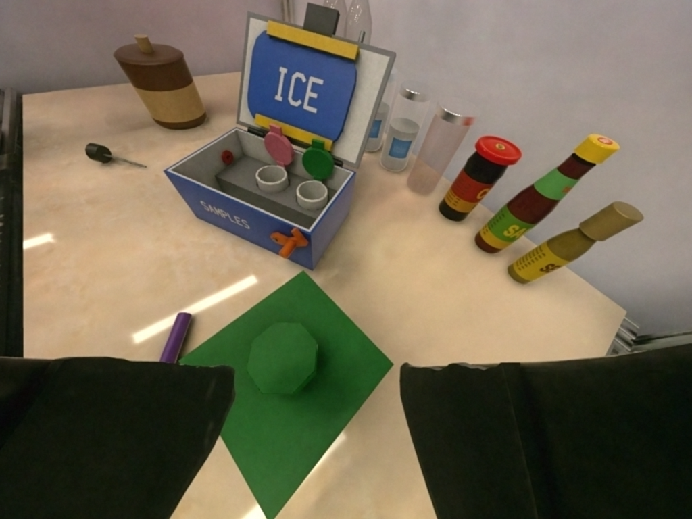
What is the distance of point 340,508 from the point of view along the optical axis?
18.8cm

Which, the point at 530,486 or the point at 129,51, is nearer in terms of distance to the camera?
the point at 530,486

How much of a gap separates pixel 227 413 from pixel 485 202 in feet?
1.848

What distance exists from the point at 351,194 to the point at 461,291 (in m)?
0.236

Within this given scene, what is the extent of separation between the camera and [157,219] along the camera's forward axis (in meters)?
0.334

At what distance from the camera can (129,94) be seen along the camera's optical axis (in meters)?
0.527

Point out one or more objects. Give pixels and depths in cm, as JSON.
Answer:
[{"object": "blue panel", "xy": [298, 95], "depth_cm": 29.4}, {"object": "green square lid", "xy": [280, 383], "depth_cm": 9.4}, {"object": "container", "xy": [317, 163], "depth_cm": 30.7}, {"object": "crock", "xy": [183, 102], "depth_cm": 43.5}, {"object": "translucent jar", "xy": [432, 150], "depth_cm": 36.3}, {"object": "small bottle", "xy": [541, 259], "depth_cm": 29.8}]

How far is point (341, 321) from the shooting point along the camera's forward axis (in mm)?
146

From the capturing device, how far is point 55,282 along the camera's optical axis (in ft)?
0.872

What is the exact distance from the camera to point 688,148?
251 mm

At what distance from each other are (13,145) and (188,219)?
42.0 centimetres

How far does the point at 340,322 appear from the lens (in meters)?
0.146

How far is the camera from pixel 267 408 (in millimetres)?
116

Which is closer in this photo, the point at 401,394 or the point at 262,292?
the point at 401,394

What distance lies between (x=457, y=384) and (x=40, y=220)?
1.836ft

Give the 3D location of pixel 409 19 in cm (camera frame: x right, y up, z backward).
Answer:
(13.2, 49.5, -42.4)

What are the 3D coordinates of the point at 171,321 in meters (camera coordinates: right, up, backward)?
(-0.218, -0.077, -0.256)

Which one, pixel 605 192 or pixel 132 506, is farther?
pixel 605 192
